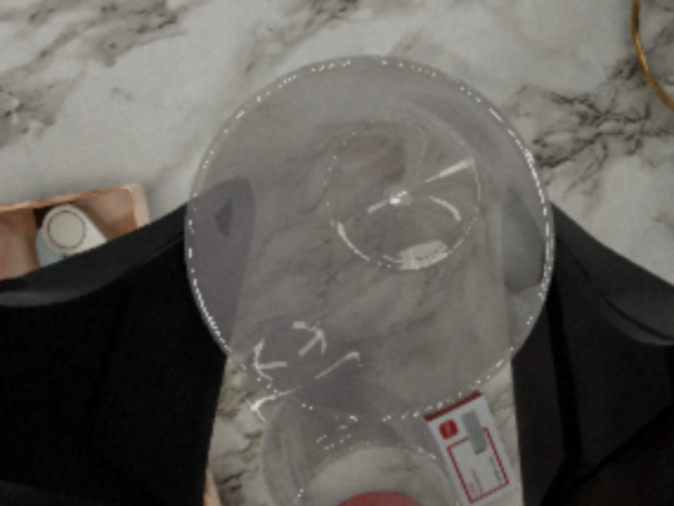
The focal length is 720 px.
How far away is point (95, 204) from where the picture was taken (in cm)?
37.5

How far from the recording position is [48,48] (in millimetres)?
364

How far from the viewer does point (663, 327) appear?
0.072 metres

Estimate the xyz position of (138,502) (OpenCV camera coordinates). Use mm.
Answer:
(-29, 37, 99)

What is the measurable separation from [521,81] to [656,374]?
0.375 m

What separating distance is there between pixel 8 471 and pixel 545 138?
1.308 feet

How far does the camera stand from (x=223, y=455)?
404 mm

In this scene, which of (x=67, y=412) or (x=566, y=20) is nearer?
(x=67, y=412)

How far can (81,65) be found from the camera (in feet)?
1.210

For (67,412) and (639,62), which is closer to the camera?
(67,412)

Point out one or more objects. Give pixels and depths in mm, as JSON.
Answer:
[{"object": "clear wine glass", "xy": [327, 258], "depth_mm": 184}]

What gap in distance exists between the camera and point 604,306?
0.282 ft

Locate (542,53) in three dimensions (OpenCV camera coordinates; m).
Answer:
(0.125, -0.121, 0.414)

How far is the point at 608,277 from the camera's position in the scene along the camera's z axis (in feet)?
0.308

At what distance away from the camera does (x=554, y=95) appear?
41.8 centimetres

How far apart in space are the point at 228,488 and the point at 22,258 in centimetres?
17.5

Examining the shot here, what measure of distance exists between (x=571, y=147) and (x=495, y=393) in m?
0.159
